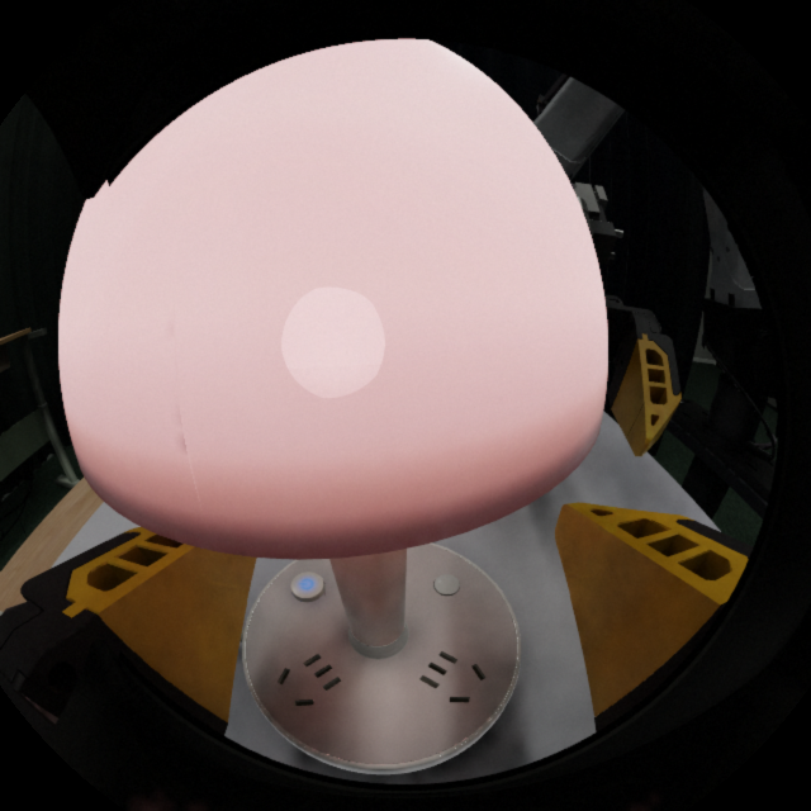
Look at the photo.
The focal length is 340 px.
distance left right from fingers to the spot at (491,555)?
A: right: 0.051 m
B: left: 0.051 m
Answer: A
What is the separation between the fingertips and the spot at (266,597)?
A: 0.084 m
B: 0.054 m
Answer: A
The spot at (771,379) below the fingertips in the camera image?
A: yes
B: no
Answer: B
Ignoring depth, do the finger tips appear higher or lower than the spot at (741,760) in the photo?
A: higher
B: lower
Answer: A
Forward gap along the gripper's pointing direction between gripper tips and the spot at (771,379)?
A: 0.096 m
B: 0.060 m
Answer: A
